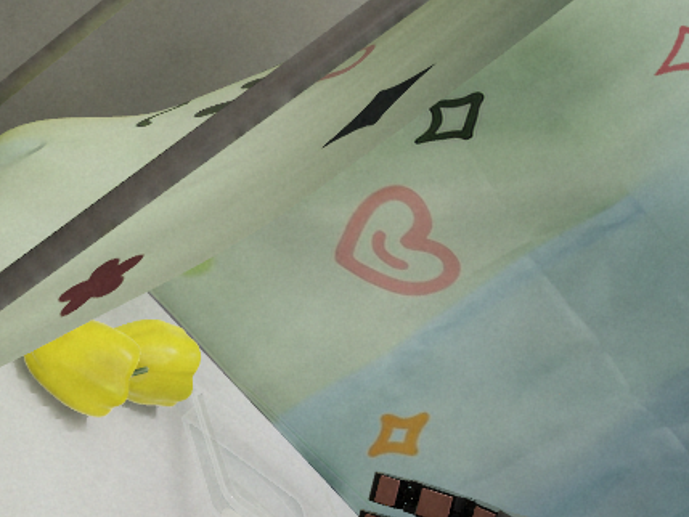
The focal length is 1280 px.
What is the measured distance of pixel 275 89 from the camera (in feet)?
2.097

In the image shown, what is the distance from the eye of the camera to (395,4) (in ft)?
2.029

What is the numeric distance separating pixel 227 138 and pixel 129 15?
3.945 feet

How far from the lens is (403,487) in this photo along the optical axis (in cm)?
113.1

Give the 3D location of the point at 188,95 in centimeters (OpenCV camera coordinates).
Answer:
(-22.6, -23.6, 185.5)

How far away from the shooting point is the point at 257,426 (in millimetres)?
1355

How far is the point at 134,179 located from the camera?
2.187 ft

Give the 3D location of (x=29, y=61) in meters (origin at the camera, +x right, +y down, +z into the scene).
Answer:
(-0.304, -0.190, 1.233)

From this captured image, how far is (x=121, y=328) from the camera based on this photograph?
1.138 meters

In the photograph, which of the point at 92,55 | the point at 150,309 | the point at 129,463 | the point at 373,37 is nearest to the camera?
the point at 373,37

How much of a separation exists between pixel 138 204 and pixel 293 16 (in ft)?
3.844

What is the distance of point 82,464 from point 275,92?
0.503 meters

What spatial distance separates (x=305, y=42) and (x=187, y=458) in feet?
2.637

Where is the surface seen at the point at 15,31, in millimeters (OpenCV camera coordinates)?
(-466, -322, 1806)

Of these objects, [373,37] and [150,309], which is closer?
[373,37]

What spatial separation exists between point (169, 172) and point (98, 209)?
0.045 m

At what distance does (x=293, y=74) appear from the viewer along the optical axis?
636 mm

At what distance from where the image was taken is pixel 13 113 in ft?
6.122

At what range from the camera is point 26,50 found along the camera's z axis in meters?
1.820

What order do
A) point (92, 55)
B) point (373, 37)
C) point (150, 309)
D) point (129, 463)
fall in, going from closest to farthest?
point (373, 37) → point (129, 463) → point (150, 309) → point (92, 55)

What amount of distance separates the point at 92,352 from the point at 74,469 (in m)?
0.095
